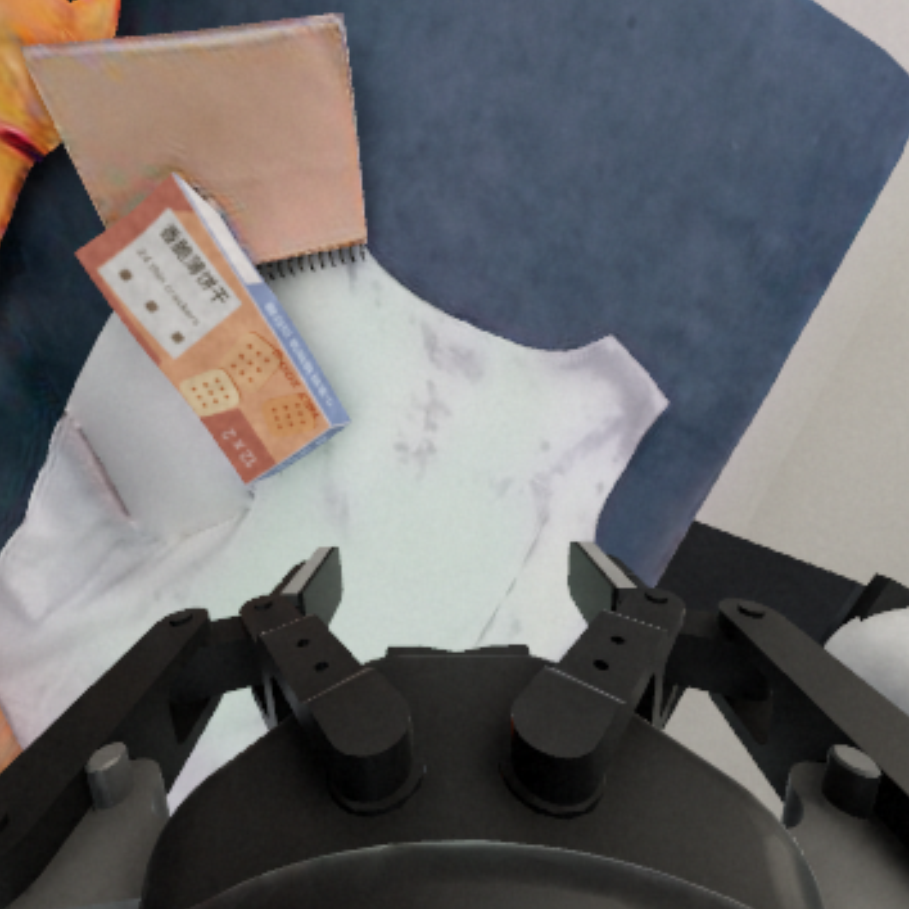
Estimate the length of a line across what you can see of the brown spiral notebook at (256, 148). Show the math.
True span: about 19.6 cm
Edges: (77, 167), (356, 138)
Apparent span = sqrt((356 - 77)^2 + (167 - 138)^2) = 281 px
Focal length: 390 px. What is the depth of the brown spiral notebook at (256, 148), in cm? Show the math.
Distance from the camera = focal length * true span / apparent span = 390 * 19.6 / 281 = 27.2 cm
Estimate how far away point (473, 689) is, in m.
0.071
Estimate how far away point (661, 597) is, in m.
0.094
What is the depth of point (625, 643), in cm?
7.3
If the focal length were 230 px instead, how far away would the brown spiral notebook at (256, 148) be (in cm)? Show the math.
Distance from the camera = focal length * true span / apparent span = 230 * 19.6 / 281 = 16.0 cm
